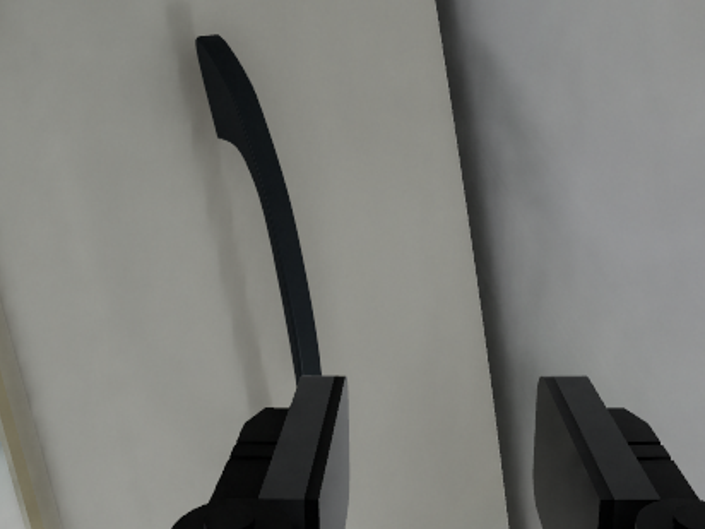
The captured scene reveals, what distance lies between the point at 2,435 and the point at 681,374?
18.2cm

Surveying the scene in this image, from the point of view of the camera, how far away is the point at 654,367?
23.9cm

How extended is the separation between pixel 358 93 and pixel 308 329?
0.264 feet

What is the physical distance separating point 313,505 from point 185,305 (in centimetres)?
13.9

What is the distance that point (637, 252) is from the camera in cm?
23.3

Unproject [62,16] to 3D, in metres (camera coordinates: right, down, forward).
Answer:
(-0.068, -0.058, 0.198)

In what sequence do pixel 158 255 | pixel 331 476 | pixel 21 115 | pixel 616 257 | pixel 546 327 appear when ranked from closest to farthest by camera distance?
pixel 331 476 → pixel 21 115 → pixel 158 255 → pixel 616 257 → pixel 546 327

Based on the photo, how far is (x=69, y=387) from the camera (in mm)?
205

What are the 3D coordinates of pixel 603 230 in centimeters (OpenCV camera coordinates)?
(7.5, -1.0, 24.1)

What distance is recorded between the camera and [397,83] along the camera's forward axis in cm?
25.5

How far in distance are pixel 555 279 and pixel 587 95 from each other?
0.06m

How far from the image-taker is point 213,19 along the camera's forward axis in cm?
21.9

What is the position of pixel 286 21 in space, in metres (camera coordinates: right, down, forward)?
(-0.018, -0.068, 0.232)

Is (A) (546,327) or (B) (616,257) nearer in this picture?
(B) (616,257)

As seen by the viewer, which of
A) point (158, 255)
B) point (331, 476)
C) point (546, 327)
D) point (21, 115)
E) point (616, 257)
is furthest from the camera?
point (546, 327)

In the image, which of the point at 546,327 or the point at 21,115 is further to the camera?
the point at 546,327

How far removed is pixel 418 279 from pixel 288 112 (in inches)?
2.73

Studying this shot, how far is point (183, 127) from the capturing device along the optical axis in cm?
21.7

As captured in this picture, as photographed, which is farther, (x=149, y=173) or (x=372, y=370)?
(x=372, y=370)

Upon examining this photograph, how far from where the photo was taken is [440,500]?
279 mm

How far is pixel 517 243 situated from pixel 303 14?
0.331 feet

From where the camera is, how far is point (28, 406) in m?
0.20

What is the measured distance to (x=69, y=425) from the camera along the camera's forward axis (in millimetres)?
206
